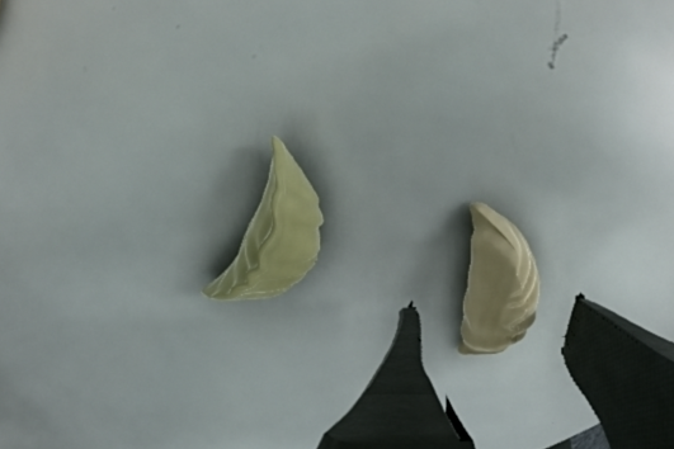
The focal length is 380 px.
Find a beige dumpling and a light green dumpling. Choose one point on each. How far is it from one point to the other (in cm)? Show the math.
Beige dumpling: at (515, 284), depth ≈ 10.8 cm
Light green dumpling: at (273, 239), depth ≈ 10.2 cm
Gap across the image ≈ 7.2 cm
Depth gap = 10.8 − 10.2 = 0.6 cm
Distance = √(gap across the image² + depth gap²) = √(7.2² + 0.6²) = 7.2 cm
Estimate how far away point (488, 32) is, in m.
0.11
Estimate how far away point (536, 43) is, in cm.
10.8
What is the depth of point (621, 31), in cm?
10.3
